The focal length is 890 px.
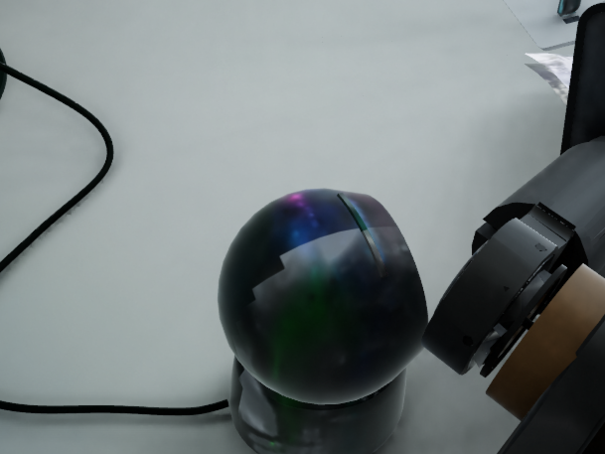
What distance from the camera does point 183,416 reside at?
45.9cm

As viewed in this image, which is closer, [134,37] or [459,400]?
[459,400]

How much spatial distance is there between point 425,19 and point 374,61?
2.31 inches

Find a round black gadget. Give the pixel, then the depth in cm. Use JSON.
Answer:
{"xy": [307, 334], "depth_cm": 34.8}

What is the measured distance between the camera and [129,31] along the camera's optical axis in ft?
2.085

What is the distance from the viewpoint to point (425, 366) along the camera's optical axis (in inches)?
18.73

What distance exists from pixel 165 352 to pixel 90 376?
4.1 centimetres

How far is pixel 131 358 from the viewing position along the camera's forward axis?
479mm

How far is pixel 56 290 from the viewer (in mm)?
505

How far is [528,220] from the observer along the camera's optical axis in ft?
0.962

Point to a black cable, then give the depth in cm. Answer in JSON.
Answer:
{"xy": [49, 220], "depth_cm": 52.8}

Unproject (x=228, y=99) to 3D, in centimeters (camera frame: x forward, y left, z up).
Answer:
(59.5, 4.9, 8.5)

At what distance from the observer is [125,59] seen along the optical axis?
0.618m

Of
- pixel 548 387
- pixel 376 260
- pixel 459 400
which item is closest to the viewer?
pixel 548 387

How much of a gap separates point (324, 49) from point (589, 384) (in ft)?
1.377

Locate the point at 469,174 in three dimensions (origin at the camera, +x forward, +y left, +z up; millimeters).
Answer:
(555, -105, 33)

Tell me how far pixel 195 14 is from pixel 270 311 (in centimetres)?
35.5

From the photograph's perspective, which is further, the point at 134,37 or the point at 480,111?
the point at 134,37

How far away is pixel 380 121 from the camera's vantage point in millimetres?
582
